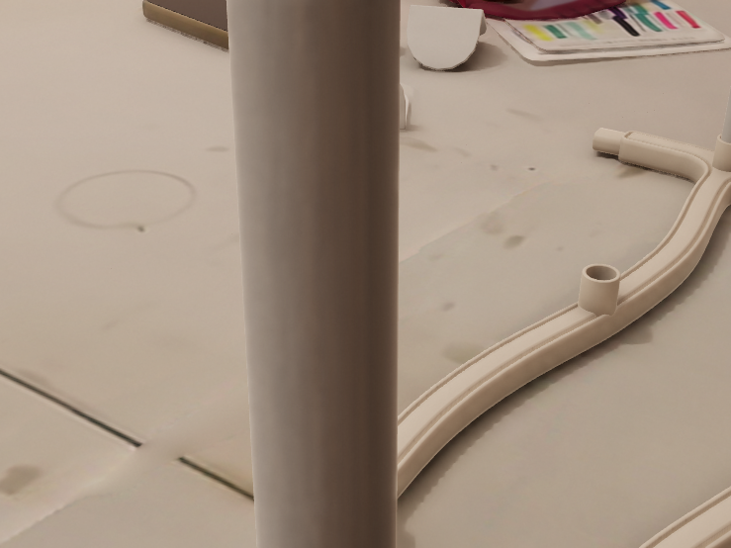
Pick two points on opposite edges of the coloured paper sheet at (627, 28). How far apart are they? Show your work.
Actual size ~ 13.5 cm
Opposite edges: (500, 35), (709, 24)
Size in pixels = sqrt((709 - 500)**2 + (35 - 24)**2) = 209 px
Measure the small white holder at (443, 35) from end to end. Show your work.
Actual size ~ 4.2 cm
Opposite edges: (406, 36), (477, 40)
Size in pixels = sqrt((477 - 406)**2 + (40 - 36)**2) = 71 px
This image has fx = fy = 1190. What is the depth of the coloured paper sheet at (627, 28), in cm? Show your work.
Depth = focal length * actual size / size in pixels = 1190 * 13.5 / 209 = 76.9 cm
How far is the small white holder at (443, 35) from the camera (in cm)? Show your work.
Depth = focal length * actual size / size in pixels = 1190 * 4.2 / 71 = 70.4 cm
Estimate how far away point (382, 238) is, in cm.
7.7
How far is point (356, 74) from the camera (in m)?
0.07
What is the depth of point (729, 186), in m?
0.54
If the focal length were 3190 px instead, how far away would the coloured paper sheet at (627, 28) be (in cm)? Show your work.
Depth = focal length * actual size / size in pixels = 3190 * 13.5 / 209 = 206.1 cm
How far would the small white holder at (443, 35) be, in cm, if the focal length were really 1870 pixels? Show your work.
Depth = focal length * actual size / size in pixels = 1870 * 4.2 / 71 = 110.6 cm
